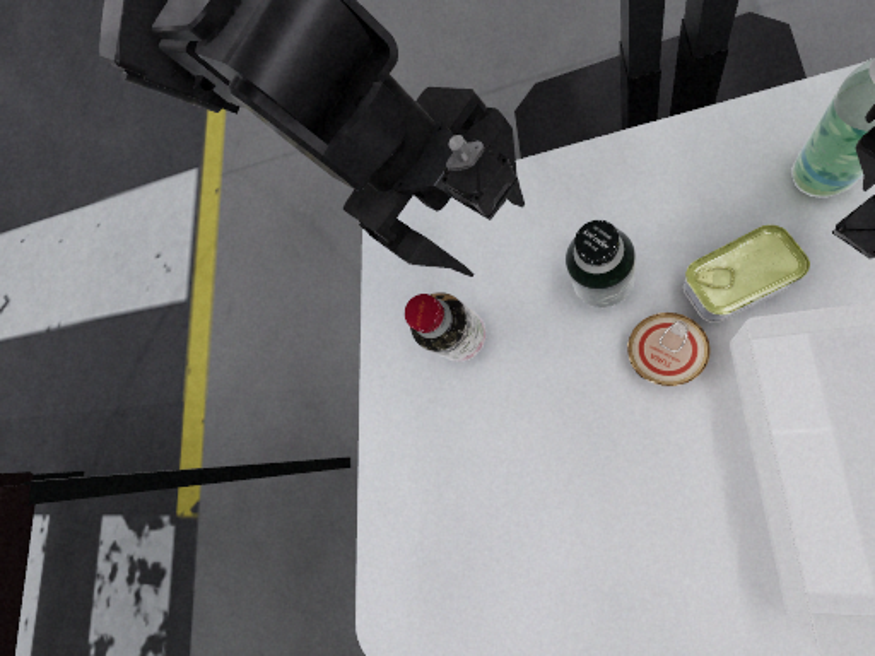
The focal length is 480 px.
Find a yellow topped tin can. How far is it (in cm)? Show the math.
Pixel: (763, 253)
Opposite edges: (729, 242), (760, 302)
Size in the image = sqrt((760 - 729)^2 + (302 - 242)^2) = 68 px
Physical size ≈ 6.6 cm
Distance = focal length * physical size / size in the image = 480 * 6.6 / 68 = 46.6 cm
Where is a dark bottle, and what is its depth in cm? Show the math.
Pixel: (616, 274)
Opposite edges: (571, 278), (635, 260)
Size in the image = sqrt((635 - 571)^2 + (278 - 260)^2) = 66 px
Physical size ≈ 6.2 cm
Distance = focal length * physical size / size in the image = 480 * 6.2 / 66 = 45.1 cm
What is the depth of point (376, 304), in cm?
65.8
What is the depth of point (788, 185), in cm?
50.3
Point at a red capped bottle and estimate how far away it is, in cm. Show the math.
Pixel: (458, 318)
Opposite edges: (437, 354), (464, 304)
Size in the image = sqrt((464 - 437)^2 + (354 - 304)^2) = 57 px
Physical size ≈ 6.1 cm
Distance = focal length * physical size / size in the image = 480 * 6.1 / 57 = 51.4 cm
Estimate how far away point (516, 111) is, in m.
1.235
